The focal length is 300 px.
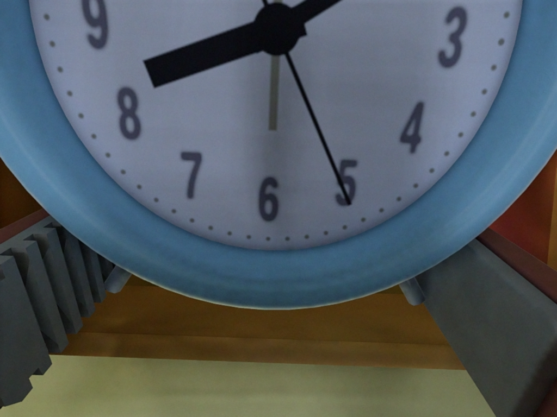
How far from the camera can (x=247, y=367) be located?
10.9cm

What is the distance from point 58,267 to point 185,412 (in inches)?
3.62

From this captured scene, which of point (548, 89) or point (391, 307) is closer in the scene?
point (548, 89)

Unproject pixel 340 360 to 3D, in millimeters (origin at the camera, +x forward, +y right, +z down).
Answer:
(67, 14, 34)

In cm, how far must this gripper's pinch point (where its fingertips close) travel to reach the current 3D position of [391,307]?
4.4

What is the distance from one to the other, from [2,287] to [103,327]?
0.124 ft

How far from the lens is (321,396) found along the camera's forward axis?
0.109 m

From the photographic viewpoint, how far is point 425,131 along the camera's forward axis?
0.047 meters

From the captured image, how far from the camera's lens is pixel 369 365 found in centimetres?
6.7

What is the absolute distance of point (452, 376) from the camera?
107mm

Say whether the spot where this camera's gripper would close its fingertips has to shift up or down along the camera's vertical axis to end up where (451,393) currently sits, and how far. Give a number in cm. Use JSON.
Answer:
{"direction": "down", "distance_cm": 6.3}

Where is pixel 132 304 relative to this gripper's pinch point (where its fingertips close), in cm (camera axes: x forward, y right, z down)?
(1.0, -3.9, 2.3)

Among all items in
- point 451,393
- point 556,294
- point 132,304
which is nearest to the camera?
point 556,294

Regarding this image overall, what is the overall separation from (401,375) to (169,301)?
0.086 metres

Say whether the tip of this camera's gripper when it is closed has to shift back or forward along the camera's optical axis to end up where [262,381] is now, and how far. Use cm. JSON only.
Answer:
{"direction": "forward", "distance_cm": 3.5}

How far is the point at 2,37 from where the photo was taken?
0.039 metres

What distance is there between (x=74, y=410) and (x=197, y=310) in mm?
79

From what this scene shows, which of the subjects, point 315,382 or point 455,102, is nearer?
point 455,102

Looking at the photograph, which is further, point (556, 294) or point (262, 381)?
point (262, 381)

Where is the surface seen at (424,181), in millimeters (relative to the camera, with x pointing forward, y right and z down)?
(49, 24, -4)

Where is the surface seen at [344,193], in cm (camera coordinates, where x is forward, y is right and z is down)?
(5.0, 1.1, -0.3)

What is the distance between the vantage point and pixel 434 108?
0.150ft

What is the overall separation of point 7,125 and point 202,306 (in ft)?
0.197

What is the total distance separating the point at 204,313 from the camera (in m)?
0.079

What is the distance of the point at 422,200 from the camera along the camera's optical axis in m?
0.049

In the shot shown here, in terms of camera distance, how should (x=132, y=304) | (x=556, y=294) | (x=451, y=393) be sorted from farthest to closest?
(x=451, y=393) > (x=132, y=304) > (x=556, y=294)
